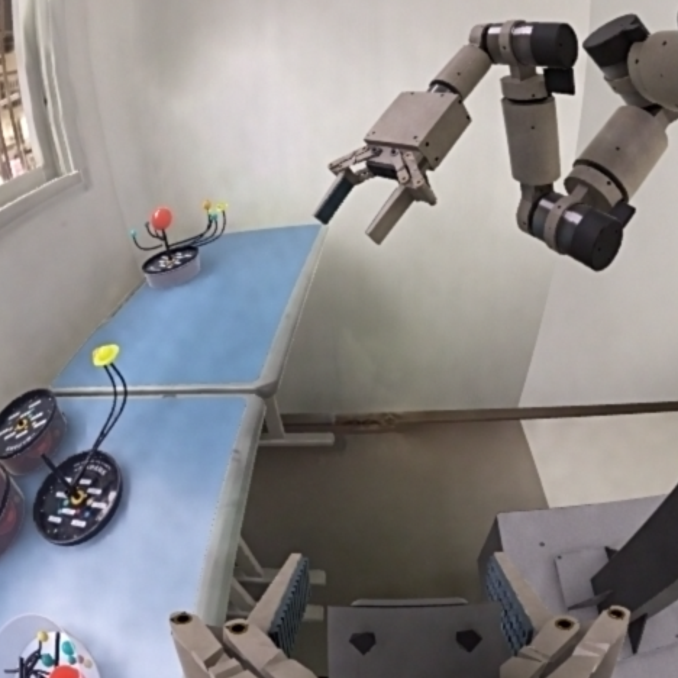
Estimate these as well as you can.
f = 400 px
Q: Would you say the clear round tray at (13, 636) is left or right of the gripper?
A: left
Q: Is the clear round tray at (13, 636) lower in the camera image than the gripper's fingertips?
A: yes
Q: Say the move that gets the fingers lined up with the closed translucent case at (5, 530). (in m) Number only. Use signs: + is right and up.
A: (-0.425, -0.082)
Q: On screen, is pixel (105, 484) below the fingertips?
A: no
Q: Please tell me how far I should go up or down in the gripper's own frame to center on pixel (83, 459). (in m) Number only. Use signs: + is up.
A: -0.019
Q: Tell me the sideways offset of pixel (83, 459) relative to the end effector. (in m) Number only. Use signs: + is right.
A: -0.371
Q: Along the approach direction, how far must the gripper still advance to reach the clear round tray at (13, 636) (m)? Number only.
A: 0.020
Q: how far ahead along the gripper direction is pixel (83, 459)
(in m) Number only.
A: 0.210
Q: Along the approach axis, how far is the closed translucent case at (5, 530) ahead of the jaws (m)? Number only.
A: 0.103
